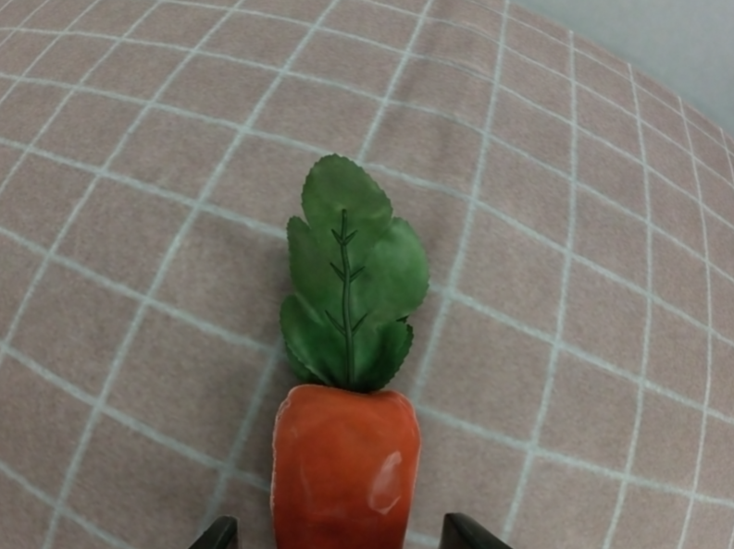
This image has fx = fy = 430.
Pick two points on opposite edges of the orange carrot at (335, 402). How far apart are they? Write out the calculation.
True size ≈ 3.2 cm
Edge pixels: (284, 400), (413, 407)
Size in pixels = √((413 - 284)² + (407 - 400)²) = 129 px
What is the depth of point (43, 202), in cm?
14.7
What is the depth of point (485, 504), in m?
0.121
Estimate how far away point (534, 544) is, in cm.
11.6
